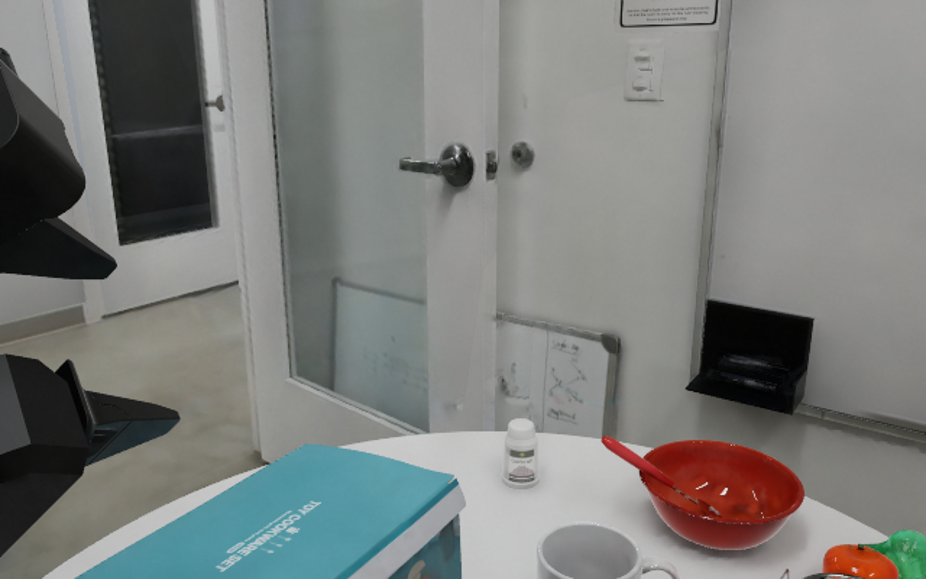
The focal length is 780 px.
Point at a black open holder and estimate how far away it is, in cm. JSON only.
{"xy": [747, 374], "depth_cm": 152.1}
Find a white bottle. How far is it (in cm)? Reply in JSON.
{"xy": [523, 443], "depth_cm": 87.0}
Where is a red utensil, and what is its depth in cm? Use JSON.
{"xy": [621, 452], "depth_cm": 79.1}
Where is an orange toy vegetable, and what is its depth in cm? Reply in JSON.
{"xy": [865, 559], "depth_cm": 68.6}
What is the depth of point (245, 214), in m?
2.20
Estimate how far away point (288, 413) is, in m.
2.26
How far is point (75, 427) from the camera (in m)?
0.23
